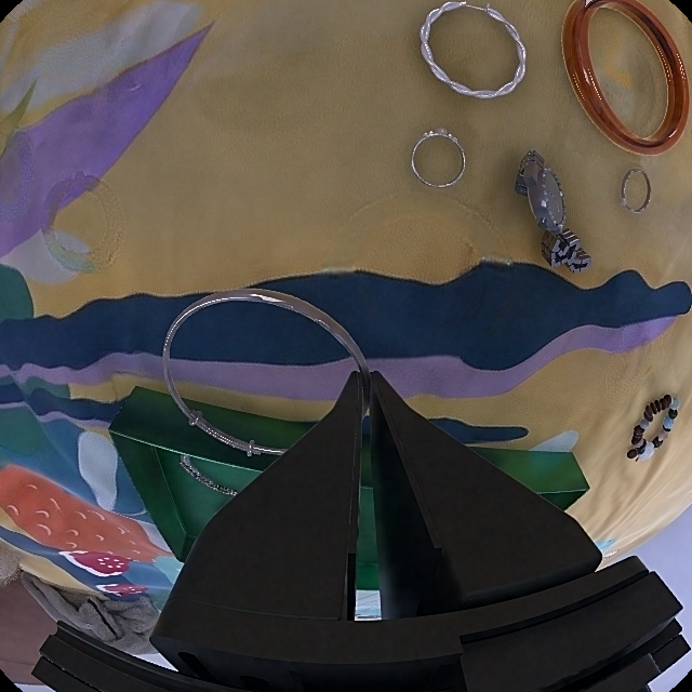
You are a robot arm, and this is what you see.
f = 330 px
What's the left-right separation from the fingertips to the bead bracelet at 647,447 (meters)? Right 0.259 meters.
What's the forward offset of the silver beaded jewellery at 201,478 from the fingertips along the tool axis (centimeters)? 7.3 centimeters.
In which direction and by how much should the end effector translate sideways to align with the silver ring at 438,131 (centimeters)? Right 2.4 centimeters.
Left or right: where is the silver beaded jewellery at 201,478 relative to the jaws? Left.
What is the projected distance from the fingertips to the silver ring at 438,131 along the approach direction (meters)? 0.007 meters.
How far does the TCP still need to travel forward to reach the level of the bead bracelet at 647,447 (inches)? 2.7 inches.
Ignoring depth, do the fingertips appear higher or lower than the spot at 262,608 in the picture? Higher.
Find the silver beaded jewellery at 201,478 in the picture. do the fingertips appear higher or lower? Higher.
